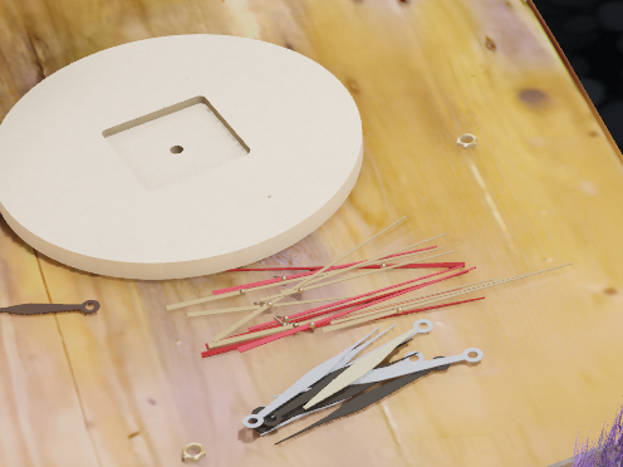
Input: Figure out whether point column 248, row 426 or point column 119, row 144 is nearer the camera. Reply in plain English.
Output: Weighing point column 119, row 144 against point column 248, row 426 for camera distance, the nearer is point column 248, row 426.
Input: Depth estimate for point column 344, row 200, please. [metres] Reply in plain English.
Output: The camera is separated from point column 344, row 200 by 1.28 meters.
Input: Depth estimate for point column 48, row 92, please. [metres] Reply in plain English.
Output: From the lens, point column 48, row 92 is about 1.36 meters away.
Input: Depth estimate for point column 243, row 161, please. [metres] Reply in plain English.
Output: The camera sees point column 243, row 161 at a depth of 1.30 meters.
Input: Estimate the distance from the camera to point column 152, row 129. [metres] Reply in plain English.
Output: The camera's distance to point column 152, row 129 comes out to 1.33 meters.
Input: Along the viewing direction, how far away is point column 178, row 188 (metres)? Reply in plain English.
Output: The camera is separated from point column 178, row 188 by 1.28 meters.
